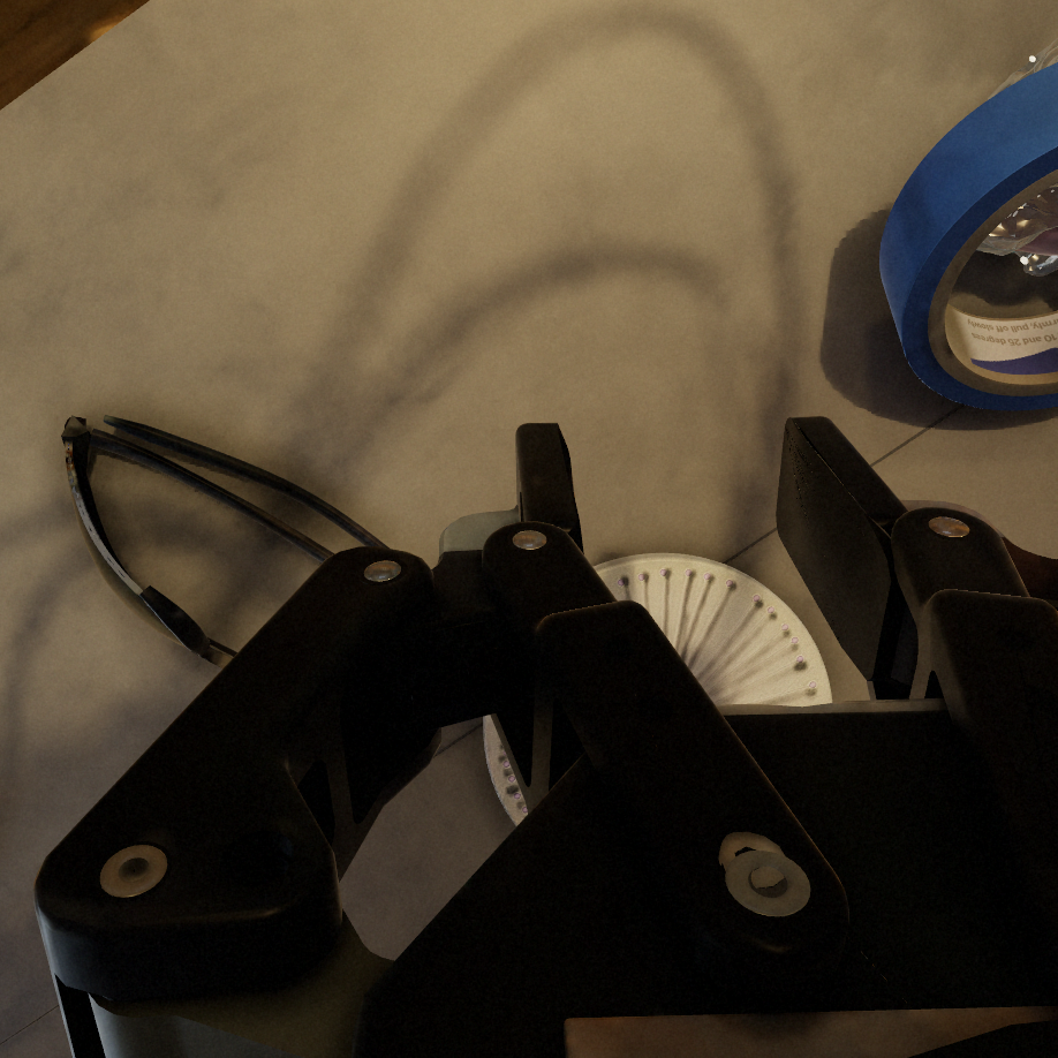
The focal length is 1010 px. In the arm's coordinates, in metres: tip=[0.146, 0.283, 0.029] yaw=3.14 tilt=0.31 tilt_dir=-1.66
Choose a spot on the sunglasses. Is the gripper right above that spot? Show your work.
Sunglasses: at (175, 618)
Going straight down, the gripper lands at: (575, 408)
Offset right in the image ≈ -0.109 m
Offset up in the image ≈ -0.047 m
Image right, in the arm's axes = (cos(yaw), sin(yaw)) = (cos(3.14), sin(3.14)) = (-1.000, 0.002)
Image up, in the arm's axes = (-sin(yaw), cos(yaw)) = (-0.002, -1.000)
Move = offset right × image right + offset up × image up = -0.109 × (-1.000, 0.002) + (-0.047) × (-0.002, -1.000) = (0.109, 0.047) m
Goal = tip + move = (0.146, 0.283) + (0.109, 0.047) = (0.255, 0.330) m
Length of the move = √(0.109² + 0.047²) = 0.119 m
Lined up (within 0.02 m)? 0.119 ≥ 0.02, so no
